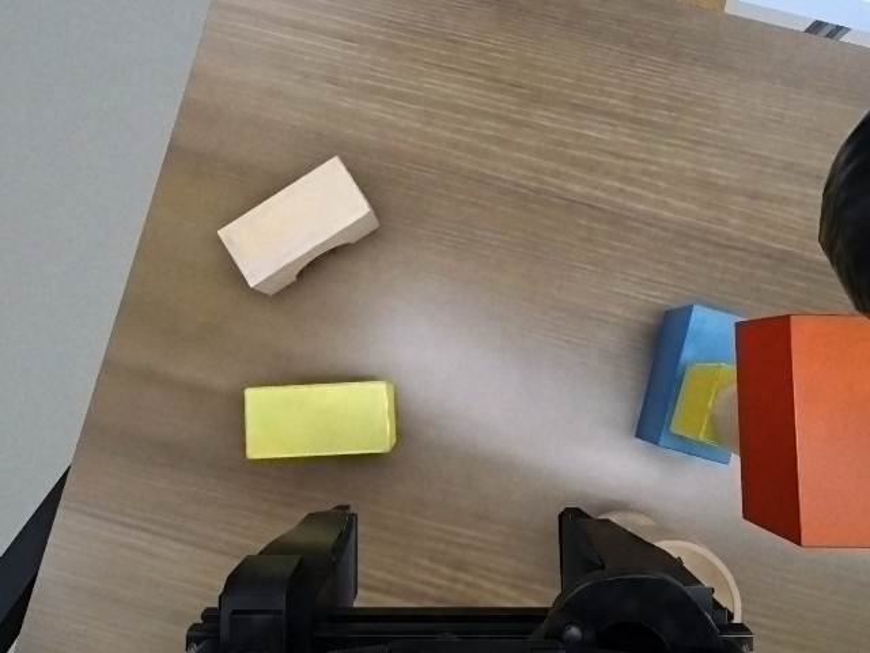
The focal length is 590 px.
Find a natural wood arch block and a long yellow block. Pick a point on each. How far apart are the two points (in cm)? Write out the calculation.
Natural wood arch block: at (340, 215), depth ≈ 25.1 cm
Long yellow block: at (324, 433), depth ≈ 24.5 cm
Difference across the image ≈ 9.2 cm
Depth difference = 25.1 - 24.5 = 0.6 cm
Straight-line distance = sqrt(difference across the image^2 + depth difference^2) = sqrt(9.2^2 + 0.6^2) = 9.2 cm
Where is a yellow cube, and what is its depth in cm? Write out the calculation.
Position in the image: (695, 393)
Edge pixels: (697, 439), (716, 363)
Size in pixels = sqrt((716 - 697)^2 + (439 - 363)^2) = 78 px
Actual size ≈ 2.9 cm
Distance = focal length * actual size / size in pixels = 590 * 2.9 / 78 = 21.9 cm
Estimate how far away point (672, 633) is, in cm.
9.6
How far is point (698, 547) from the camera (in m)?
0.21
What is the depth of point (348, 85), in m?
0.28
